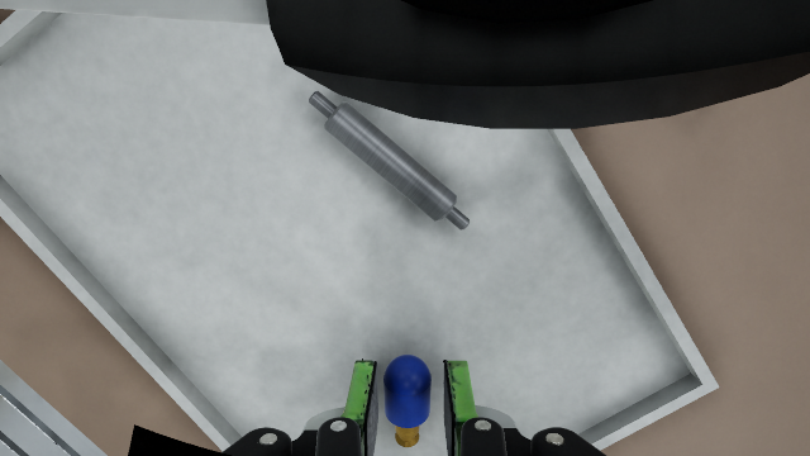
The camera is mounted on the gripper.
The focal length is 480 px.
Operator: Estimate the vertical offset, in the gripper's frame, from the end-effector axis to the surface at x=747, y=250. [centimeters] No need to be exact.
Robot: Move 5cm up.
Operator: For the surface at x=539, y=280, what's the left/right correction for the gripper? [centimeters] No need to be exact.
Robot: Looks like 5cm to the right.
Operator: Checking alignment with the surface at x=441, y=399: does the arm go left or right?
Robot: Right!
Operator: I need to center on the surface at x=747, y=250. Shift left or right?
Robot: The answer is right.
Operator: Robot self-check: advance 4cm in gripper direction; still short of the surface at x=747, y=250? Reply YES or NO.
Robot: NO
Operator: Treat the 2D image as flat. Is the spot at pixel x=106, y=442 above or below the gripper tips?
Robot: In the 2D image, the spot at pixel x=106, y=442 is below the gripper tips.
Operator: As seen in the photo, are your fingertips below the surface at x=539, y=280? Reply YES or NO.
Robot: YES.
